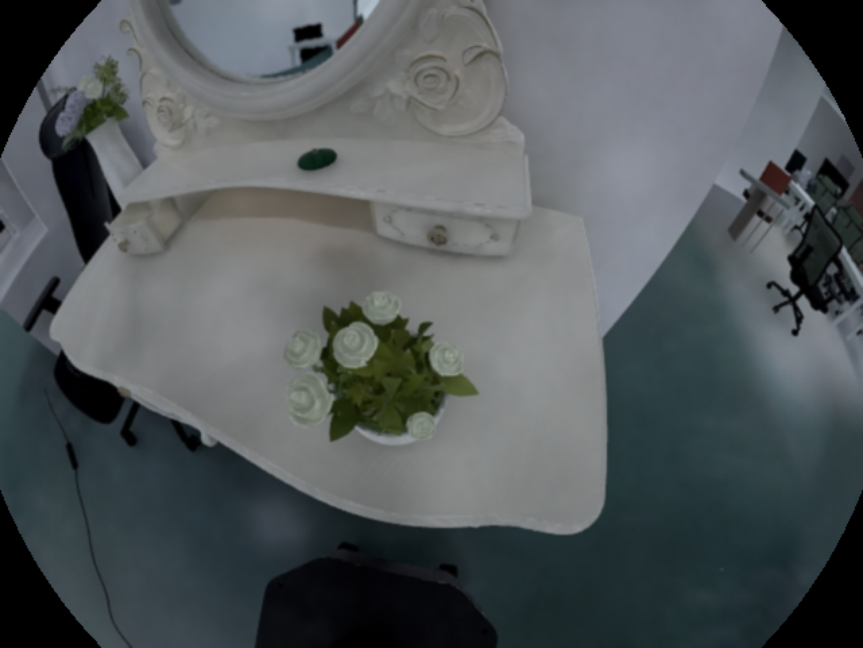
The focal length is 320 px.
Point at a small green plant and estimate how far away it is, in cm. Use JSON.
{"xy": [359, 363], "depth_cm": 17.1}
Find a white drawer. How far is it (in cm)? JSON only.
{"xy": [165, 216], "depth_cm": 39.9}
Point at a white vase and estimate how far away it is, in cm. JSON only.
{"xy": [113, 165], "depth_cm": 35.9}
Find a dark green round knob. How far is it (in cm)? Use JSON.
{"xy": [316, 154], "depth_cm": 34.3}
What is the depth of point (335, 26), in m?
0.268
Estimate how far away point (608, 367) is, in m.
1.156
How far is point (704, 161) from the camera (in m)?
0.321
